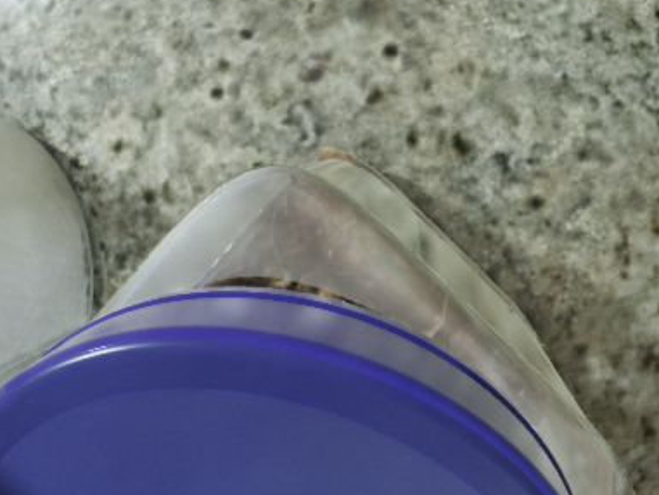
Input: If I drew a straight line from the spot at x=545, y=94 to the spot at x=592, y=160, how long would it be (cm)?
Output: The vector from the spot at x=545, y=94 to the spot at x=592, y=160 has a length of 3.1 centimetres.
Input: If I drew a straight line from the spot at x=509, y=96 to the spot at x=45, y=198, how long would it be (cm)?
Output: The vector from the spot at x=509, y=96 to the spot at x=45, y=198 has a length of 17.9 centimetres.
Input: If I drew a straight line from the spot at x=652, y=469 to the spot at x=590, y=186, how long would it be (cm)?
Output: The vector from the spot at x=652, y=469 to the spot at x=590, y=186 has a length of 12.8 centimetres.
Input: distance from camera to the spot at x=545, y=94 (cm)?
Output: From the viewpoint of this photo, the spot at x=545, y=94 is 23.5 centimetres away.
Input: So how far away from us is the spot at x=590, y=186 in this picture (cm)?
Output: The scene depth at the spot at x=590, y=186 is 23.8 centimetres.
